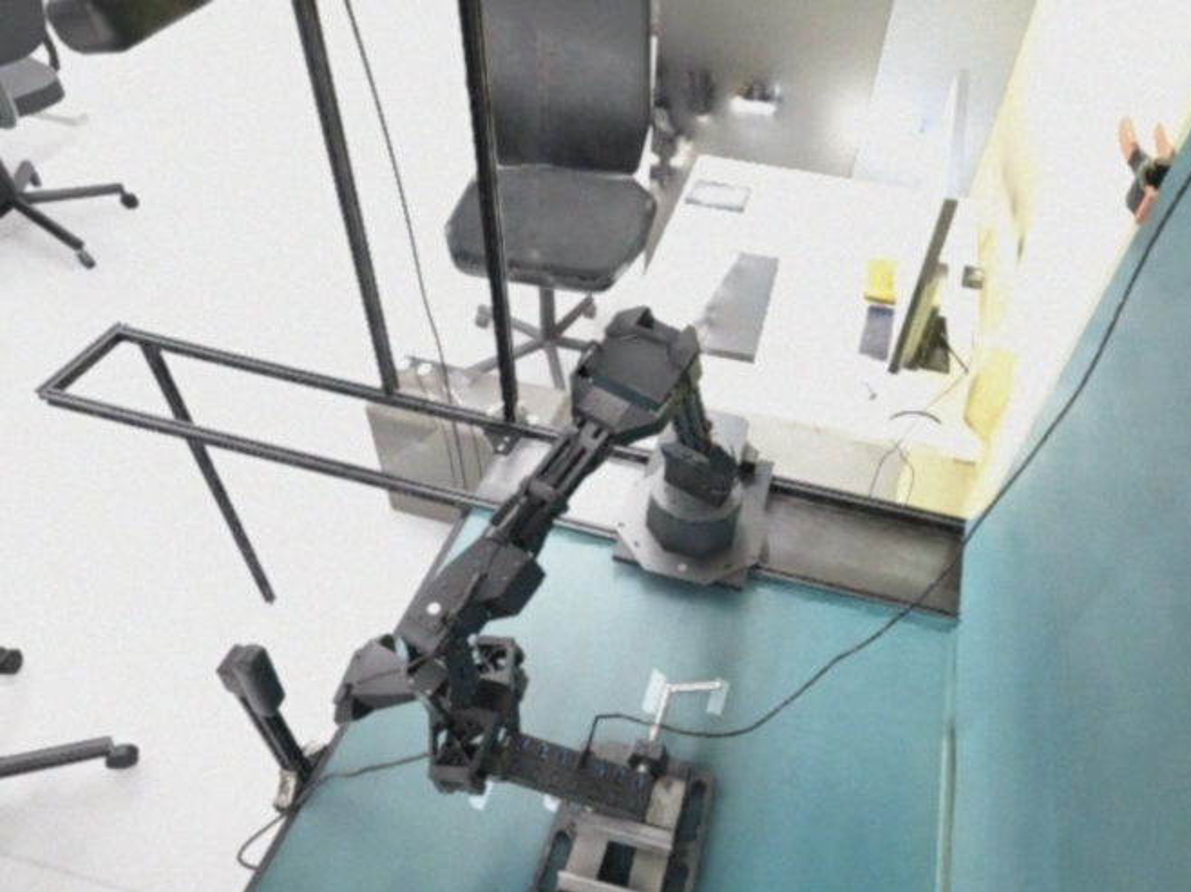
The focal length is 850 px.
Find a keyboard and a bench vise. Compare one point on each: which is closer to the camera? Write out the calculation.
Keyboard: pixel (735, 313), depth ≈ 158.6 cm
Bench vise: pixel (654, 842), depth ≈ 86.4 cm
Comparison: 86.4 < 158.6
Closer: bench vise
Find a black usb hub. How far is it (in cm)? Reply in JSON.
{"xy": [612, 795], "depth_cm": 86.1}
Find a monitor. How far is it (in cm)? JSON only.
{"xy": [916, 312], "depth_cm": 137.0}
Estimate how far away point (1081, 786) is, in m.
0.736
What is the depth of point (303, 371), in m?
1.341
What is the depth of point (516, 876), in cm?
88.3
